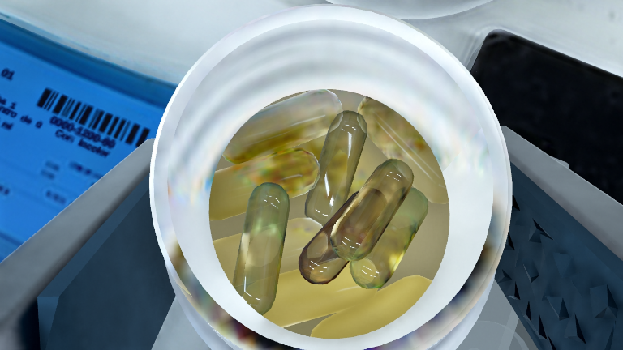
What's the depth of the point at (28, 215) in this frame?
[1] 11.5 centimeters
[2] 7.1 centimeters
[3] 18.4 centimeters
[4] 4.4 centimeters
3
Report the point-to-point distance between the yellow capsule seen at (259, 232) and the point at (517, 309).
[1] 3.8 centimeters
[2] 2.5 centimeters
1
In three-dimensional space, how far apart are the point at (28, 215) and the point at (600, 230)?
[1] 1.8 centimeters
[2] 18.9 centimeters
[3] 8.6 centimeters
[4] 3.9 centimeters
2
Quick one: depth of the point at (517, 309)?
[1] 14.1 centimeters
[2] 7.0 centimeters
2
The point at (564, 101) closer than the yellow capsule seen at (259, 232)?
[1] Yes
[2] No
2
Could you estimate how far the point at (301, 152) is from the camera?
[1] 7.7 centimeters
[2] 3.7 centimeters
1
